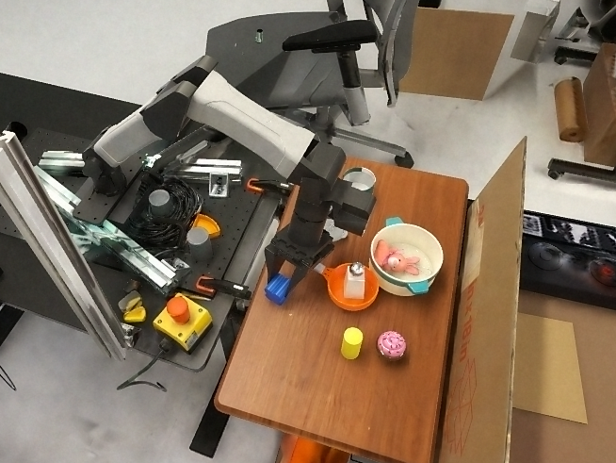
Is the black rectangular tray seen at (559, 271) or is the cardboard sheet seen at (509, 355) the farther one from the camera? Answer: The black rectangular tray.
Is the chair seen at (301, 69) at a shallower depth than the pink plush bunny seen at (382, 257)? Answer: No.
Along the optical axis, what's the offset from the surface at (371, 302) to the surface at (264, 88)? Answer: 744 mm.
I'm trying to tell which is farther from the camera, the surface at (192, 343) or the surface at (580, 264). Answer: The surface at (580, 264).
